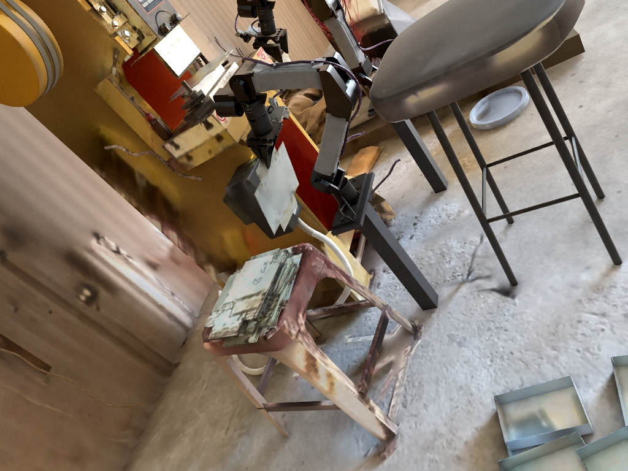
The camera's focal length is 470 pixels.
Taking 1 m as the threshold, is the grey metal sheet at x=274, y=202 beyond it from the camera? Yes or no?
Yes.
the dark grey stool at x=470, y=49 vs the spot at x=600, y=127, which is further away
The spot at x=600, y=127.
Can you tell how far the grey tray at x=531, y=424 is from the camera? A rough figure will do.
Approx. 1.2 m.
Is the red stool at x=291, y=343 at less than 2 m from the camera? Yes or no?
Yes.
So is the spot at x=116, y=364 further from the camera than 0.9 m, would you say? Yes or no?
Yes.
What's the depth of the spot at x=305, y=260 in this frame? A rough figure will do.
Approx. 1.3 m.
